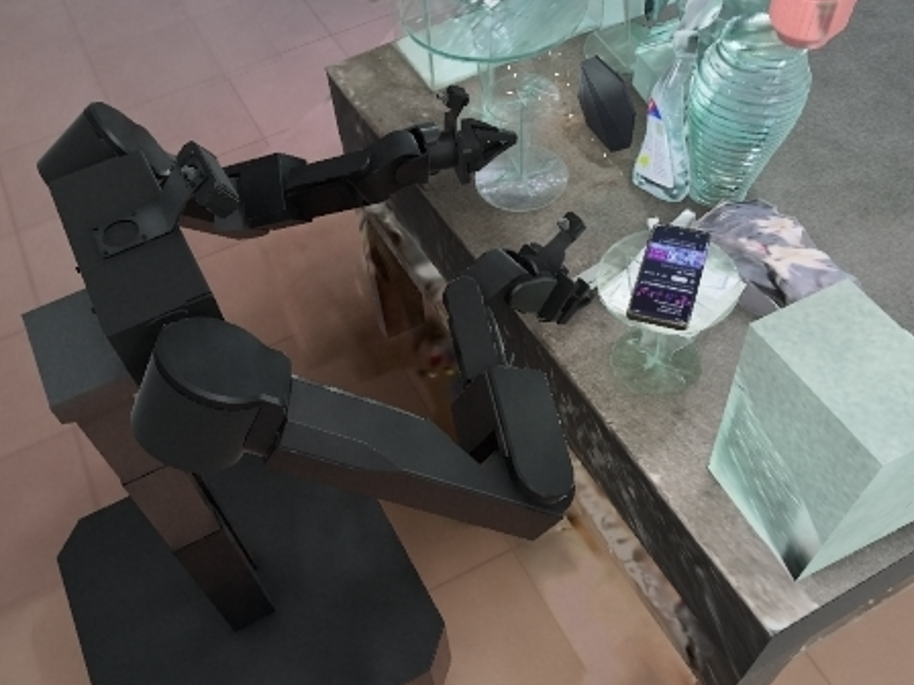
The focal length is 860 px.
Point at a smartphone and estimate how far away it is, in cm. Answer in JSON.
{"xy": [659, 268], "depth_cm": 103.7}
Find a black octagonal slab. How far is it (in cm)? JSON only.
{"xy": [594, 92], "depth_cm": 139.8}
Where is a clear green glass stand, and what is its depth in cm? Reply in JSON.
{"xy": [527, 166], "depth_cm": 138.4}
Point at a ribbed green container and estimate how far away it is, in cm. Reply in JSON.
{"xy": [741, 107], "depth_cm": 115.6}
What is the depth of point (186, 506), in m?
1.218
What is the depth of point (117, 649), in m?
1.570
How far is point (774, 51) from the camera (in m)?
1.128
